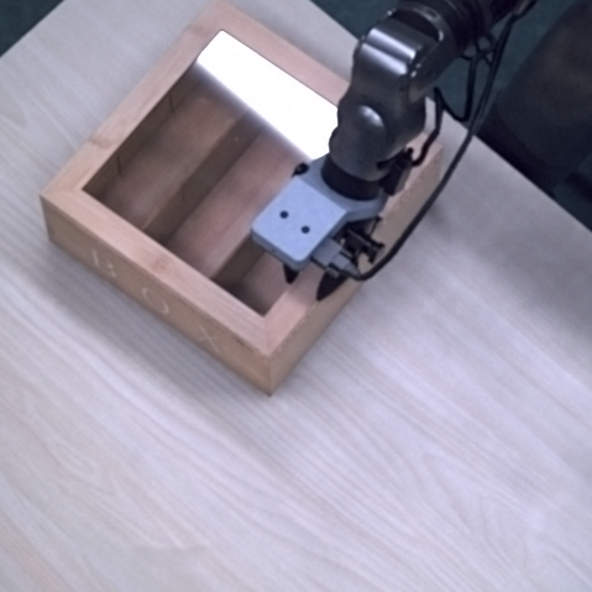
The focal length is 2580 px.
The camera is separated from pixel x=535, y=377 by 206 cm.
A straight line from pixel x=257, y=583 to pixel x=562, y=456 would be 26 cm long.
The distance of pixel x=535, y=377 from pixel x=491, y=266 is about 10 cm.
